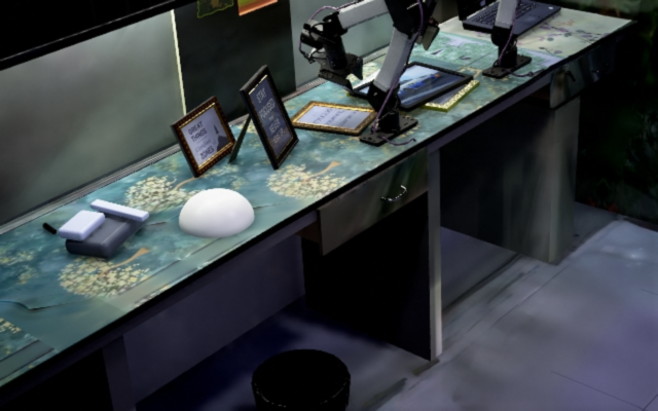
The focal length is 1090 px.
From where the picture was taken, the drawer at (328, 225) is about 2.86 m away.
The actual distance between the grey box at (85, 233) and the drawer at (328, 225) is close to 0.64 m.
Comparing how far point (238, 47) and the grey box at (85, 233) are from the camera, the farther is point (238, 47).
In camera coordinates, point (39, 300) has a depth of 2.46 m.
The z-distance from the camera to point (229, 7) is 3.16 m.
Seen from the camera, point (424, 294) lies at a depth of 3.42 m.
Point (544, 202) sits 3.92 m from the camera.
